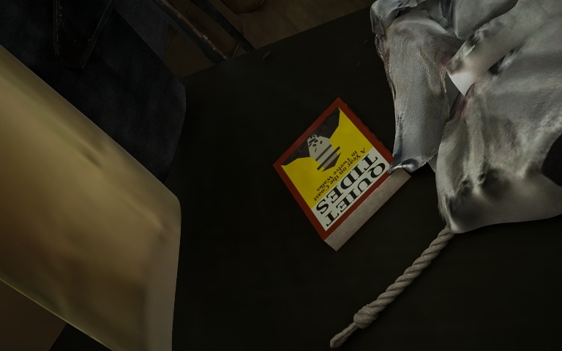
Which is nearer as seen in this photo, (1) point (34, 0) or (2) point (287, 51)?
(1) point (34, 0)

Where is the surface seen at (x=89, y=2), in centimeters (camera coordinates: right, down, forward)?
(-23.6, -21.4, 135.7)

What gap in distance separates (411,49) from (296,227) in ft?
0.738

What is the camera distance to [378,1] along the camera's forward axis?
3.987 ft

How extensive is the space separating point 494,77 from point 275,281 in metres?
0.317

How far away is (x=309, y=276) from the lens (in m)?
1.096

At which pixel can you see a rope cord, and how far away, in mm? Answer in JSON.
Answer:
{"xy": [392, 291], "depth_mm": 985}

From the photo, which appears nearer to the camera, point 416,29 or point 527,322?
point 527,322

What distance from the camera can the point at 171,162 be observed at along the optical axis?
4.574 ft

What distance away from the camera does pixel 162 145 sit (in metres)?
1.391

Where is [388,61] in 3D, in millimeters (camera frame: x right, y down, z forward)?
(110, -118, 1128)

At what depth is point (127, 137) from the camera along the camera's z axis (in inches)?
53.60

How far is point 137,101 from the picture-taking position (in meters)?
1.376

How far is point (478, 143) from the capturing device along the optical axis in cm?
95.3

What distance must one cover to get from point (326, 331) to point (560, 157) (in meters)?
0.285

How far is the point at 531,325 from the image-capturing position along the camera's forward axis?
2.831 feet

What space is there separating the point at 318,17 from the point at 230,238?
2.728 feet

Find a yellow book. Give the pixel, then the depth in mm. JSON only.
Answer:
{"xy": [341, 160], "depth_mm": 1140}

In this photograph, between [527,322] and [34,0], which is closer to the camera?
[527,322]
